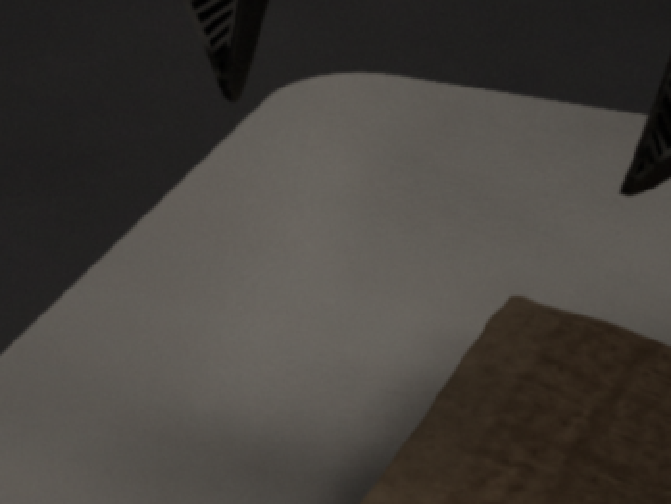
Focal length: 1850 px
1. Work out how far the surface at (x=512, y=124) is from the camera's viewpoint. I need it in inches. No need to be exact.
26 in
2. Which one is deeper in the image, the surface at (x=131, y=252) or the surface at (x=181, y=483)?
the surface at (x=131, y=252)
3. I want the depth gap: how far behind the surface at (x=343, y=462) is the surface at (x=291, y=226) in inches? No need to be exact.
5 in
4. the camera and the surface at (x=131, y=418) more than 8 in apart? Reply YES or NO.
YES
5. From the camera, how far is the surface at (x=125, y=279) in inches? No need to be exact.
22 in
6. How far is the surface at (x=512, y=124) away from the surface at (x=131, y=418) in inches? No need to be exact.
9 in
